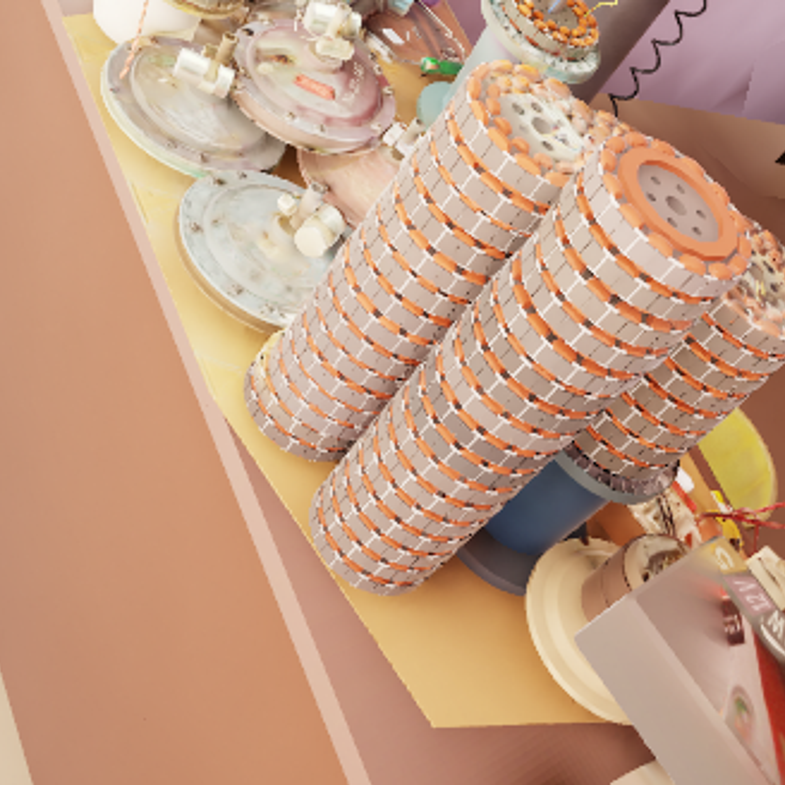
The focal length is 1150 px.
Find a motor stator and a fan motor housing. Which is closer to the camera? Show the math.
Motor stator: pixel (647, 223), depth ≈ 67.5 cm
Fan motor housing: pixel (166, 75), depth ≈ 109.8 cm
Comparison: 67.5 < 109.8
Closer to the camera: motor stator
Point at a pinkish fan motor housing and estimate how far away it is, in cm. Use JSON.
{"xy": [317, 63], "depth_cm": 112.3}
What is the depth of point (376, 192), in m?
1.154
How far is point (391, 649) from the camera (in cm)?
93.0
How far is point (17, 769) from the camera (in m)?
1.455
